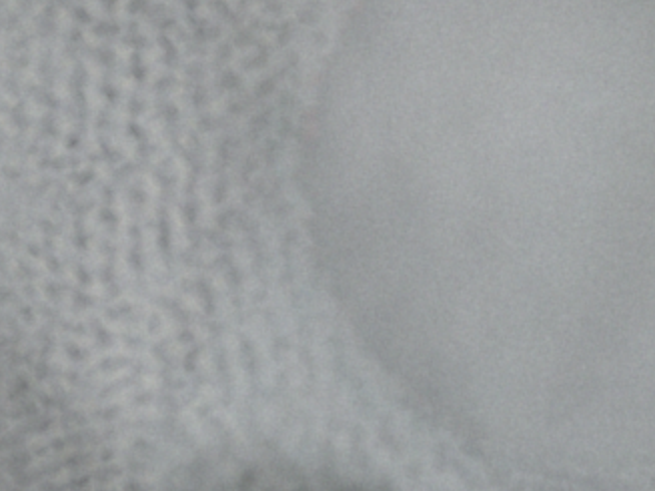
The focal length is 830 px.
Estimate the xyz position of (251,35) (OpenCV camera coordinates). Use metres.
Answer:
(-0.012, -0.034, 0.136)

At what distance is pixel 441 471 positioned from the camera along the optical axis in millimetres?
134

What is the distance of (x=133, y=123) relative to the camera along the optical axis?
0.136 meters

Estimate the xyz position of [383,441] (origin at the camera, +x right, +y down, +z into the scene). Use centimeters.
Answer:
(0.9, 3.2, 13.4)

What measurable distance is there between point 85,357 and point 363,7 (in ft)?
0.240

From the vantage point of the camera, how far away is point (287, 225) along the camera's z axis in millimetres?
135

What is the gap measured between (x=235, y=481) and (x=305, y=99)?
0.064 m

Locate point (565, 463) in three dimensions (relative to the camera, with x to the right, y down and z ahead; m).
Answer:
(0.039, 0.035, 0.133)

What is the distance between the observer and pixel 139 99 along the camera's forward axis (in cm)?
13.6

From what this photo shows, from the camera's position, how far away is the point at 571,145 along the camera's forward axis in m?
0.135

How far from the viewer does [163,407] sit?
5.29 inches

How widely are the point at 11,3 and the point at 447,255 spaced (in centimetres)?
8.3

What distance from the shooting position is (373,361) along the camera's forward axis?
5.29 inches

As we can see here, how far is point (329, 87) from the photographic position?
136 mm

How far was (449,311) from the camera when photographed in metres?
0.135

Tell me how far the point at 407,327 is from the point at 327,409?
0.061ft

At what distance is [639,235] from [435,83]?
4.1 cm
